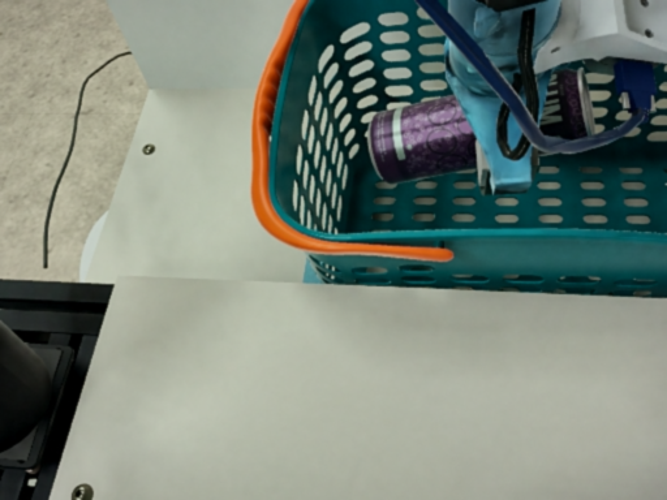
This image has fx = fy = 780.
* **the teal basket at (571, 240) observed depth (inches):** 17
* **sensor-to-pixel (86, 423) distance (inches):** 19
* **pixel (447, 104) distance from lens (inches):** 22
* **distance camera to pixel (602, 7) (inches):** 16
